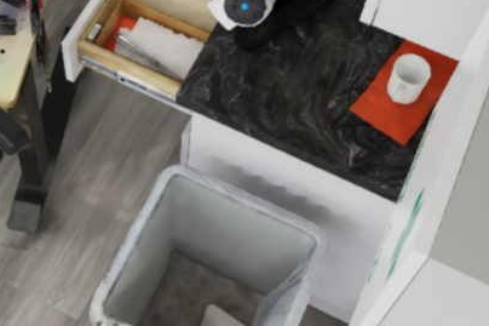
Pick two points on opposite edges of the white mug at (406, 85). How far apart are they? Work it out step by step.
Real size ≈ 10.0 cm
Edge pixels: (401, 102), (417, 55)
Size in the image = √((417 − 401)² + (102 − 55)²) = 50 px
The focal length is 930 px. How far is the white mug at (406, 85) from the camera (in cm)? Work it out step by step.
Distance = focal length × real size ÷ size in the image = 930 × 10.0 ÷ 50 = 186.0 cm
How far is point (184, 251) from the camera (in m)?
2.310
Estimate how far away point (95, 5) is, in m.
2.066
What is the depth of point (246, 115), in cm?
187.1
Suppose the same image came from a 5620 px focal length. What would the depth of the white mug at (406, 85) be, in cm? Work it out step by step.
Distance = focal length × real size ÷ size in the image = 5620 × 10.0 ÷ 50 = 1124.0 cm
